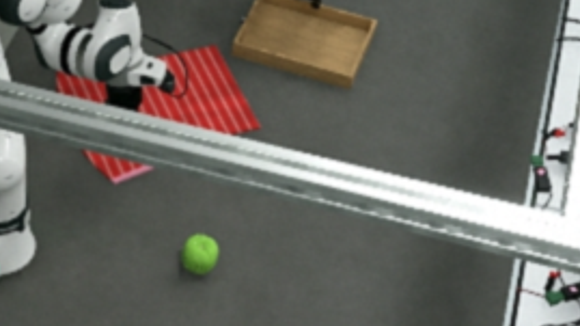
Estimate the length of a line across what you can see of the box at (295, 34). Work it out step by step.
Real size: about 29.8 cm
Endpoints: (241, 19), (364, 55)
Size in the image = sqrt((364 - 241)^2 + (55 - 19)^2) = 128 px
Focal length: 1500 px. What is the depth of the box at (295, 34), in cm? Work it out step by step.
Distance from the camera = focal length * real size / size in the image = 1500 * 29.8 / 128 = 349.2 cm
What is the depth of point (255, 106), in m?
3.371
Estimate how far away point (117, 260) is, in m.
3.055
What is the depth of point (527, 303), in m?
3.010
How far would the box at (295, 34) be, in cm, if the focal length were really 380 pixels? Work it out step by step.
Distance from the camera = focal length * real size / size in the image = 380 * 29.8 / 128 = 88.5 cm
